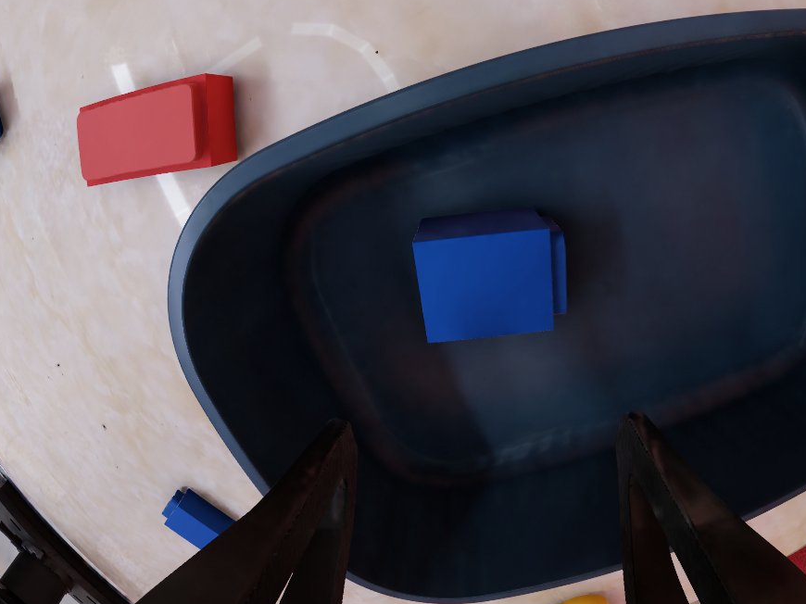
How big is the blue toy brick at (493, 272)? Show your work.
Actual size ≈ 4.3 cm
Edge pixels: (417, 281), (566, 265)
Size in the image = √((566 − 417)² + (281 − 265)²) = 150 px
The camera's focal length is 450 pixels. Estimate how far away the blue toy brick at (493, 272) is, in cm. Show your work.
Depth = focal length × actual size / size in the image = 450 × 4.3 / 150 = 12.9 cm
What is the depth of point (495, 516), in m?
0.170
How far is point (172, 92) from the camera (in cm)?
11.4
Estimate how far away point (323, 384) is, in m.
0.166
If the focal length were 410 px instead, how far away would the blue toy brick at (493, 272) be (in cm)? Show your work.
Depth = focal length × actual size / size in the image = 410 × 4.3 / 150 = 11.8 cm
